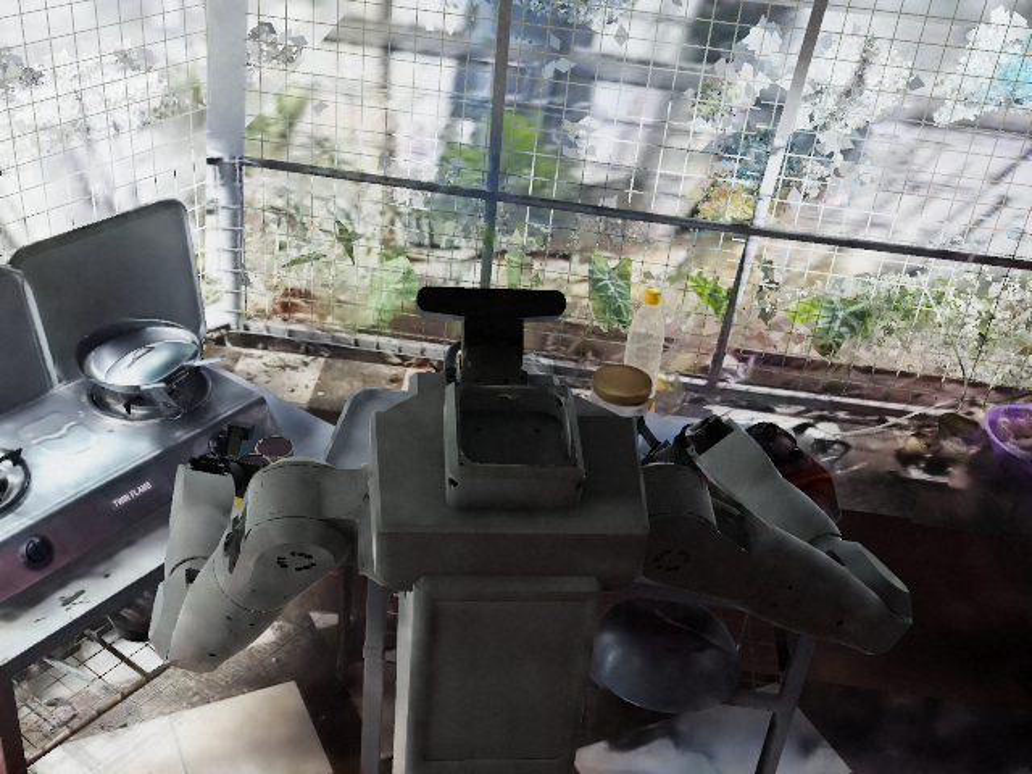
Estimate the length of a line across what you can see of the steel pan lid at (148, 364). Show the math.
True size ~ 18.9 cm
Opposite edges: (105, 375), (198, 352)
Size in the image = sqrt((198 - 105)**2 + (375 - 352)**2) = 96 px
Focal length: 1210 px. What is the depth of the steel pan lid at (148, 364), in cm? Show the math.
Distance from the camera = focal length * true size / size in the image = 1210 * 18.9 / 96 = 238.2 cm
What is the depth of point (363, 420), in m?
2.351
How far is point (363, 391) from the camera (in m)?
2.408
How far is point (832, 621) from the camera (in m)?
1.541
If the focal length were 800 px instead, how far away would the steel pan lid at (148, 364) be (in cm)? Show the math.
Distance from the camera = focal length * true size / size in the image = 800 * 18.9 / 96 = 157.5 cm
